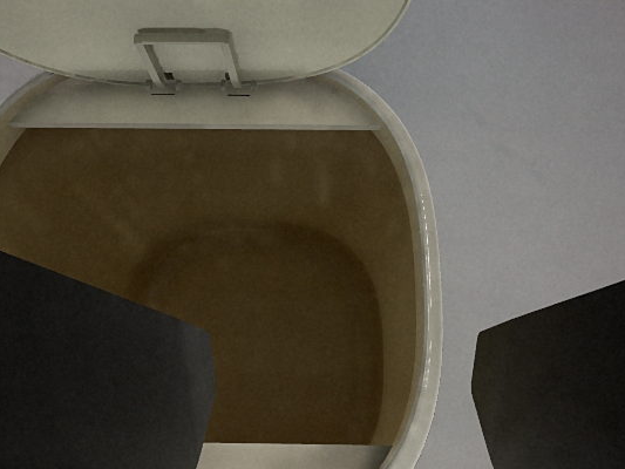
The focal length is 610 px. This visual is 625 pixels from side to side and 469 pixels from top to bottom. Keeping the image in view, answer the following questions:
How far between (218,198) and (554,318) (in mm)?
229

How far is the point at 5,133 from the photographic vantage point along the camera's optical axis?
0.589 ft

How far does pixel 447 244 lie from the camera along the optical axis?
30.1 centimetres

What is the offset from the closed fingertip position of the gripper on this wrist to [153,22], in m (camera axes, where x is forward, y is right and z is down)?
(0.062, -0.046, -0.073)

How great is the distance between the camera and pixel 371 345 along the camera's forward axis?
0.281 meters

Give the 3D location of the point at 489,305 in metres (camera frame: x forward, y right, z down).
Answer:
(0.289, 0.085, 0.034)

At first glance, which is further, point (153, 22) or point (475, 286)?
point (475, 286)

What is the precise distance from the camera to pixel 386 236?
0.230 meters

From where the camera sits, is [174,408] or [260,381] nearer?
[174,408]

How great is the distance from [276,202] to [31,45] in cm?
13.2

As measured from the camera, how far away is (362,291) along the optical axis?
290mm

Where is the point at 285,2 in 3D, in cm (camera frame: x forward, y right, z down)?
(14.6, -0.6, -5.6)

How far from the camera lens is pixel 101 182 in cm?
23.6

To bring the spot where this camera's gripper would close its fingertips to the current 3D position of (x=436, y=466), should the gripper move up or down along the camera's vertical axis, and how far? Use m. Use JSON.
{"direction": "down", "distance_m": 0.082}

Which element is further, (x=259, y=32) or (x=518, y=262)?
(x=518, y=262)

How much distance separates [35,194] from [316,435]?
0.153 meters

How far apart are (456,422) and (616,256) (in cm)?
11.5

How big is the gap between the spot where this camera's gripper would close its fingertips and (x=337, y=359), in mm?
191

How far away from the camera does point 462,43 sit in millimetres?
342

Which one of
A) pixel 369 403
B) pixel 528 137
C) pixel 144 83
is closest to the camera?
pixel 144 83

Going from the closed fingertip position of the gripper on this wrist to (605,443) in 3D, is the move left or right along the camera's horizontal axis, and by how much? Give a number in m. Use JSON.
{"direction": "right", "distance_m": 0.020}

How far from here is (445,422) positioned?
10.68 inches

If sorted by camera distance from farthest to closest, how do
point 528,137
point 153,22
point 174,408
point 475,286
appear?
1. point 528,137
2. point 475,286
3. point 153,22
4. point 174,408

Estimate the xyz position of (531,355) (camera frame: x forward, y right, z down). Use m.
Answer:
(0.067, 0.025, 0.014)

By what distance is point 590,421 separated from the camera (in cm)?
5.4

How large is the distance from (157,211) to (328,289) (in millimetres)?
88

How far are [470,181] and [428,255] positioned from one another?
172 mm
